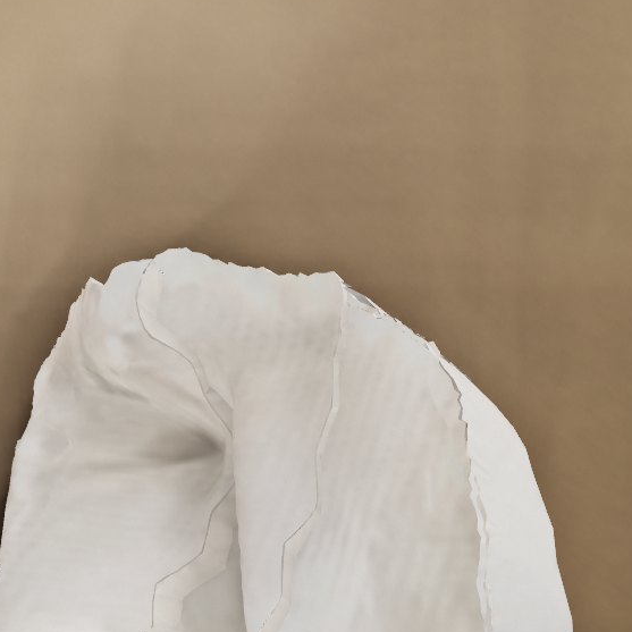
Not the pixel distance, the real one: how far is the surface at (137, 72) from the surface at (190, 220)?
19 mm
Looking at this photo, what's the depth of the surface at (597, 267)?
120 mm
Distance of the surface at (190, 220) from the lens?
117 mm
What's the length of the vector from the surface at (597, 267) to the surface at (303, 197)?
36 mm
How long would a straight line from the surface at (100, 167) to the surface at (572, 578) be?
74 mm
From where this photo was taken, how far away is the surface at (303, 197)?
118 mm
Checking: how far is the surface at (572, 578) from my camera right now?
116 mm
